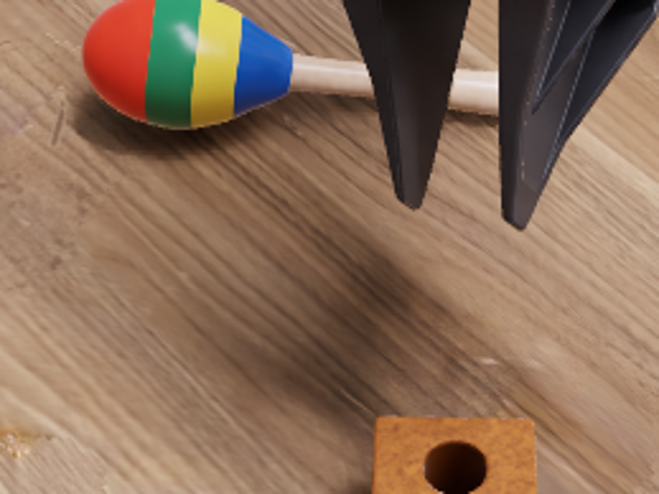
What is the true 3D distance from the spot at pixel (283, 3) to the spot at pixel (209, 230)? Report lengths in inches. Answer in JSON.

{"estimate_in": 5.9}

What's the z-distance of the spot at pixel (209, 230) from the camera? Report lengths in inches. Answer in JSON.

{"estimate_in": 23.3}

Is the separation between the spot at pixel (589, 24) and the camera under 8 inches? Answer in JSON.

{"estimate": false}

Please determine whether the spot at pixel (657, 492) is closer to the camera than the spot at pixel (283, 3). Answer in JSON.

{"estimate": true}

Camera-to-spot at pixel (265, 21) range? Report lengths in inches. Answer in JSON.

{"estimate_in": 26.9}

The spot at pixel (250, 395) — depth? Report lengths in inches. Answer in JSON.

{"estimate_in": 21.0}

